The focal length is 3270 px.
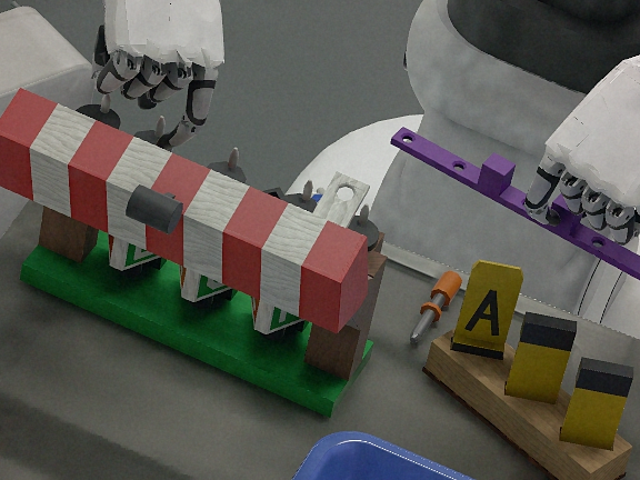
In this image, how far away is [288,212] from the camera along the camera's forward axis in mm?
2098

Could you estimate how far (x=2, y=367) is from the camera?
2234 mm

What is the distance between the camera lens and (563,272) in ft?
9.248

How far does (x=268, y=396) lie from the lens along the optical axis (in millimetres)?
2256

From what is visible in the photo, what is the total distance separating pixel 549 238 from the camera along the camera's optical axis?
281.4 cm

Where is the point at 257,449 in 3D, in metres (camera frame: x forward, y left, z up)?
(2.216, 0.043, -0.142)

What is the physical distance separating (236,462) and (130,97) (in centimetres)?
25.9

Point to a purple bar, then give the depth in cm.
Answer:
(495,183), 222.6 cm

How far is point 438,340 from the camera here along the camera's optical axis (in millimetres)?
2281

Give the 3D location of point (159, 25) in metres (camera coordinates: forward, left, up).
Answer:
(2.123, 0.104, 0.140)

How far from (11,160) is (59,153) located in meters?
0.042

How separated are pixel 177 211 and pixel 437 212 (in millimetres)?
791

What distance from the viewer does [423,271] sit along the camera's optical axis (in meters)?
2.377

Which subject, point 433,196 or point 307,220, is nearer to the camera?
point 307,220

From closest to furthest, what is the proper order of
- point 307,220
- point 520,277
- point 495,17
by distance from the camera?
point 307,220
point 520,277
point 495,17

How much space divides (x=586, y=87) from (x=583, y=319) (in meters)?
0.413

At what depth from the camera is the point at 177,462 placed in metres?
2.195

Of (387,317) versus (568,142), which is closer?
(568,142)
